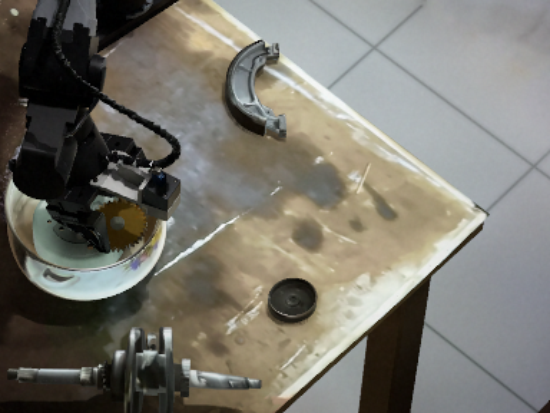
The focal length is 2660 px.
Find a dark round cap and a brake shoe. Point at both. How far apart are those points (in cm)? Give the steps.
Dark round cap: at (290, 291), depth ≈ 295.1 cm
Brake shoe: at (249, 65), depth ≈ 310.5 cm
Offset in the image plane ≈ 26.2 cm
Depth offset = 310.5 − 295.1 = 15.4 cm
Total distance = √(offset in the image plane² + depth offset²) = √(26.2² + 15.4²) = 30.4 cm
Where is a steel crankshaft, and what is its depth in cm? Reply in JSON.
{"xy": [132, 374], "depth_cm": 280.2}
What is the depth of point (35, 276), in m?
2.912
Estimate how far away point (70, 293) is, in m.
2.909
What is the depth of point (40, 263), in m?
2.889
